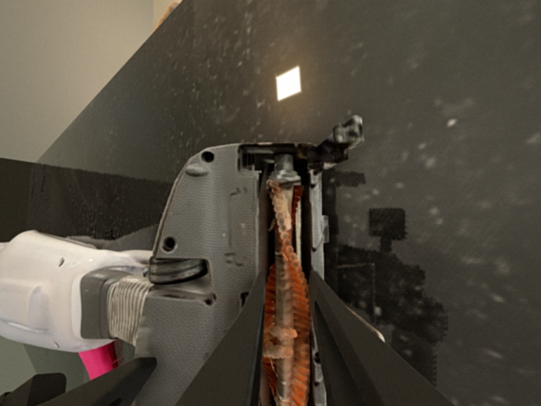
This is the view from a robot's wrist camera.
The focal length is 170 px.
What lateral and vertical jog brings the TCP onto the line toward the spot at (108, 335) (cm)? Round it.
15 centimetres left, 8 centimetres down
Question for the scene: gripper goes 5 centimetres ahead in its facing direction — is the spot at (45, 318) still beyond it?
no
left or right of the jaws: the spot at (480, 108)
right
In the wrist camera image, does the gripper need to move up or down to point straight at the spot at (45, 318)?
down
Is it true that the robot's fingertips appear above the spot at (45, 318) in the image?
yes
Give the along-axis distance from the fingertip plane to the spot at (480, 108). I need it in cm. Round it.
4 centimetres
